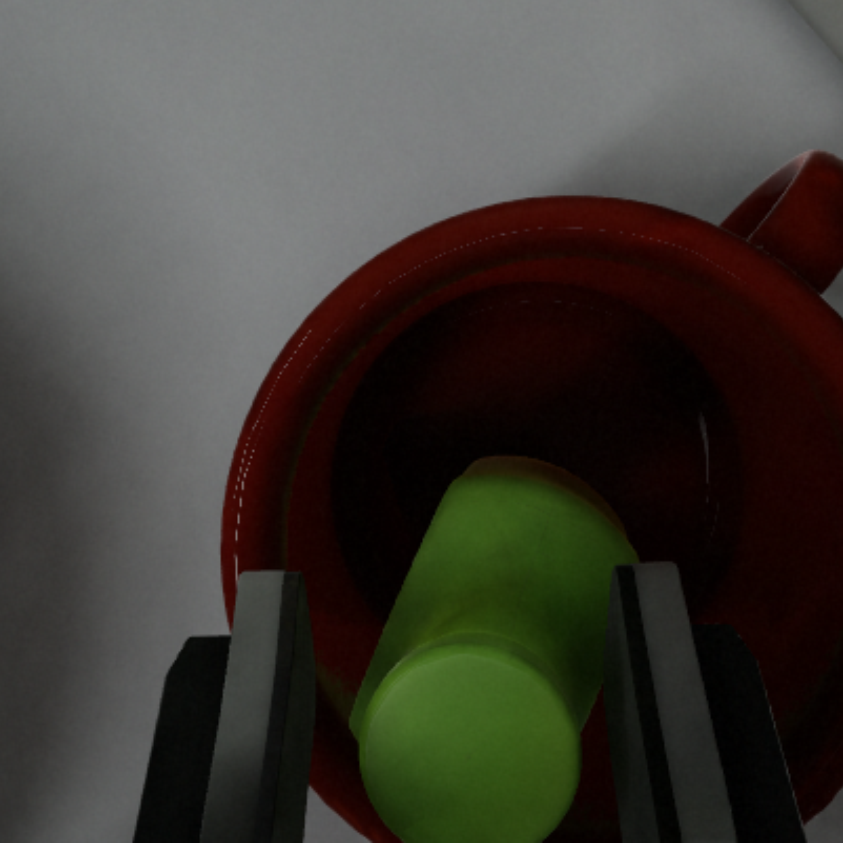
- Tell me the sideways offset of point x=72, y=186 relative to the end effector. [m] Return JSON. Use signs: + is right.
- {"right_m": -0.075}
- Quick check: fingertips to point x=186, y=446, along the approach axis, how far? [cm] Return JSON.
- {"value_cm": 9.1}
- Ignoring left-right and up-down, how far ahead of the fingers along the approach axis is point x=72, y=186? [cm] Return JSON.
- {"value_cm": 12.0}
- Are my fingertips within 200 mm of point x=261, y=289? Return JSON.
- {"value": true}
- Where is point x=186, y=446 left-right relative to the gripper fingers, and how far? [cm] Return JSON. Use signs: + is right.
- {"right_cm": -5.3}
